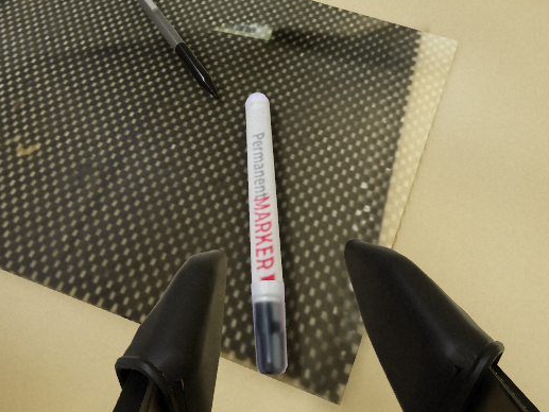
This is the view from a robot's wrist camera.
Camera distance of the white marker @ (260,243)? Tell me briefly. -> Roughly 15.3 cm from the viewpoint.
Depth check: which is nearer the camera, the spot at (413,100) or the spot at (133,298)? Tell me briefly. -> The spot at (133,298) is closest.
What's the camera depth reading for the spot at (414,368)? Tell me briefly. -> Around 6.3 cm.
